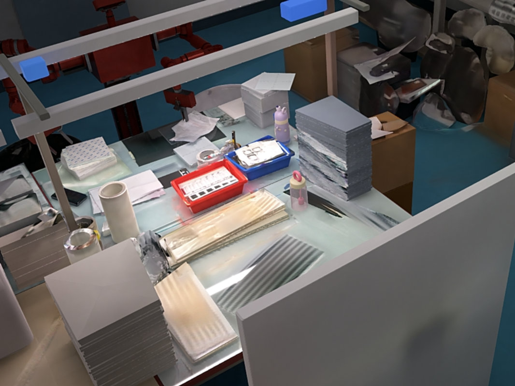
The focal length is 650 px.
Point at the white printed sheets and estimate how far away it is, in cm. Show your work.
Location: (86, 149)
Endpoints: (69, 156), (106, 145)
Span in the image = sqrt((106 - 69)^2 + (156 - 145)^2) = 39 px
Real span: about 17.9 cm
Depth = focal length * real span / span in the image = 650 * 17.9 / 39 = 298.3 cm
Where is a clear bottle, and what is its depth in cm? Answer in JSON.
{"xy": [299, 201], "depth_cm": 280.2}
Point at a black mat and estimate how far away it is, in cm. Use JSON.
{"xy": [151, 149], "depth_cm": 330.4}
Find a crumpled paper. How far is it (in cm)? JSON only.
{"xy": [186, 129], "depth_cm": 340.2}
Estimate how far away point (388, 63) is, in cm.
471.0
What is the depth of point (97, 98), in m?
2.086
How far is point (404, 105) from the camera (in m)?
4.698
